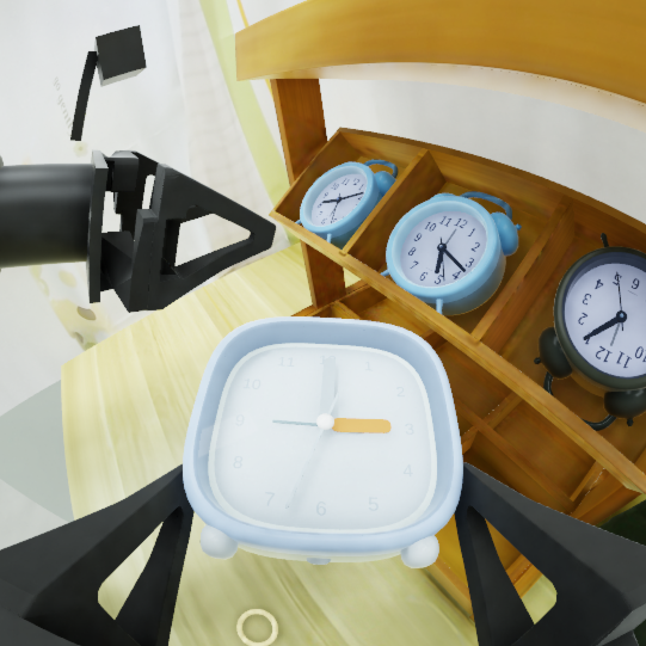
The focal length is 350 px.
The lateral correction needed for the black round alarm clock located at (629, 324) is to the right.
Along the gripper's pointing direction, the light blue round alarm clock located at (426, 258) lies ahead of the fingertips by 15.9 cm.
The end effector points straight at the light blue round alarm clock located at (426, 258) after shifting 7.3 cm to the right and 4.9 cm up.
